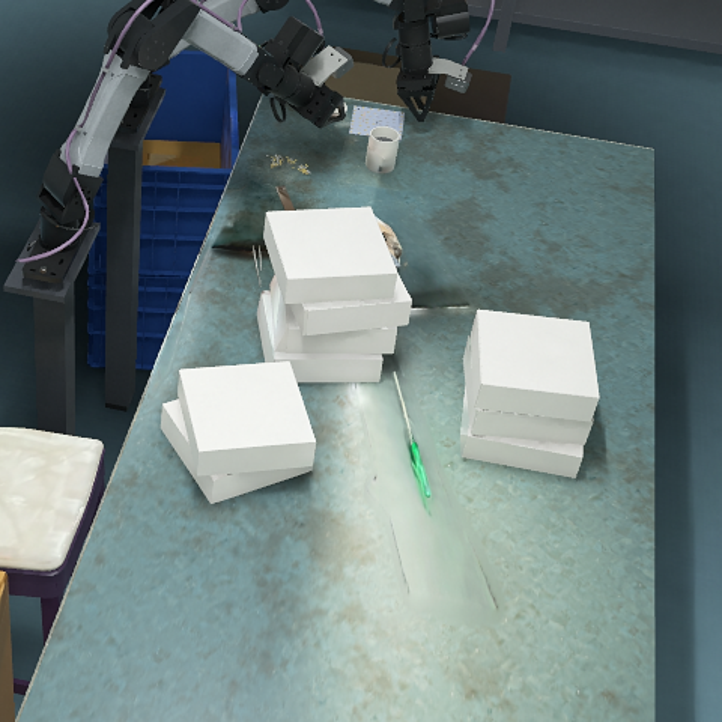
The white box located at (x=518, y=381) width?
0.17 meters

